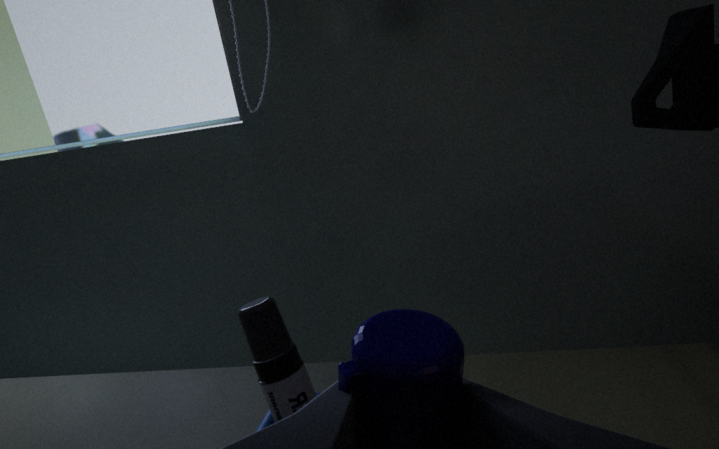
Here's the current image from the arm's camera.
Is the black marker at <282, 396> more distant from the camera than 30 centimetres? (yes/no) no
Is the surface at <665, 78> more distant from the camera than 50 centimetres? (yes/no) no
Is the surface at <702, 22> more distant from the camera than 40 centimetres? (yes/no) no
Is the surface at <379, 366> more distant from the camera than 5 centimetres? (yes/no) yes
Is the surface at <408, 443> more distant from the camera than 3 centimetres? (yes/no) yes
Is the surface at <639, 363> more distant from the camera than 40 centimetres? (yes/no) no
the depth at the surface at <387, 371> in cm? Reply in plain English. I'd estimate 7 centimetres.
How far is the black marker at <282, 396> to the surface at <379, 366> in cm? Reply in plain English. About 9 centimetres.
